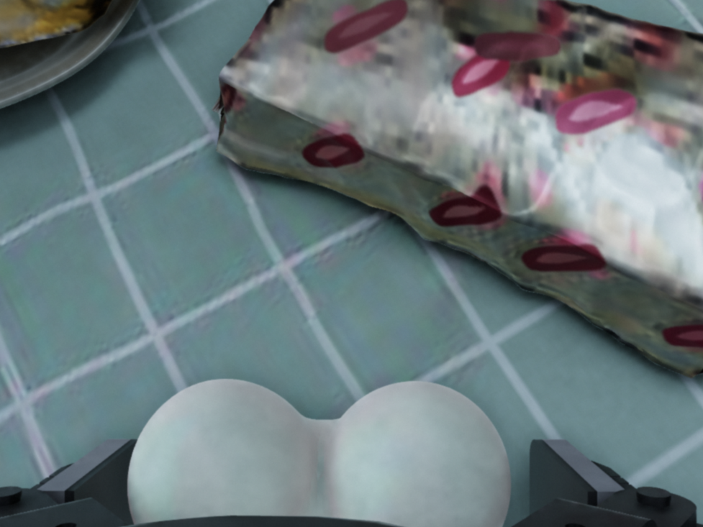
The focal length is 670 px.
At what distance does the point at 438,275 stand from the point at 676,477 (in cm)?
7.8

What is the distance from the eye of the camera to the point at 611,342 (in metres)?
0.179

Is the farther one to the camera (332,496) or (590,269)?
(590,269)

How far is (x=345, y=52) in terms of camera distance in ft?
0.581

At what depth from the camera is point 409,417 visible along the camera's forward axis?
4.62 inches

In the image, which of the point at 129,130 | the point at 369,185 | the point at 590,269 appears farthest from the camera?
the point at 129,130

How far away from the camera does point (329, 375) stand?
0.580 feet

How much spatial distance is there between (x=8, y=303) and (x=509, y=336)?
0.451 ft

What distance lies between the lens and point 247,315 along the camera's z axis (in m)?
0.183

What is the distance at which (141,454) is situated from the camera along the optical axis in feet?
0.393

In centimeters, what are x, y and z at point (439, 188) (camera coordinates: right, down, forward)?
(2.2, -1.9, 16.6)

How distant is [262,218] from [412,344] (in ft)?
0.185

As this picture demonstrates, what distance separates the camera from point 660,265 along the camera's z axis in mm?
154

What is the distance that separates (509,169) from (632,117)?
3.5cm

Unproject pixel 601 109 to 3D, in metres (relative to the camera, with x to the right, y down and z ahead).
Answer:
(0.063, -0.039, 0.170)

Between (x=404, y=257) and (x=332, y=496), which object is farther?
(x=404, y=257)

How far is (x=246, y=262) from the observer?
18.9 cm

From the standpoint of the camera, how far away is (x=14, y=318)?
0.603 ft

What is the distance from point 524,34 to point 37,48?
0.151 meters

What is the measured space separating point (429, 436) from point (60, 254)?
12.7 cm

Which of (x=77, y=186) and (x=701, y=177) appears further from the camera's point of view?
(x=77, y=186)

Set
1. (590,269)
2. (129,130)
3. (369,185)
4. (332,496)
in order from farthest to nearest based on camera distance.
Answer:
(129,130) → (369,185) → (590,269) → (332,496)

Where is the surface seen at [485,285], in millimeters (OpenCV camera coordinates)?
(37, 6, 185)
